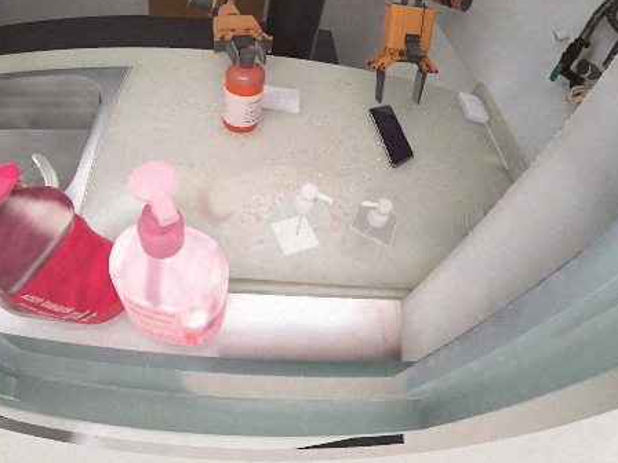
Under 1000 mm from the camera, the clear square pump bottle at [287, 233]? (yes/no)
Yes
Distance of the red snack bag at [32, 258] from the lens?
257 mm
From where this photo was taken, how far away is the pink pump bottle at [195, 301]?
317 mm
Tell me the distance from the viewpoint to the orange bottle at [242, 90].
618 mm
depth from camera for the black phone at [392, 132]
781 mm
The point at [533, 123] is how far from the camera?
770 mm
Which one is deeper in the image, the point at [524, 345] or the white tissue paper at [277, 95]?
The white tissue paper at [277, 95]
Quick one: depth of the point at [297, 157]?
701 mm
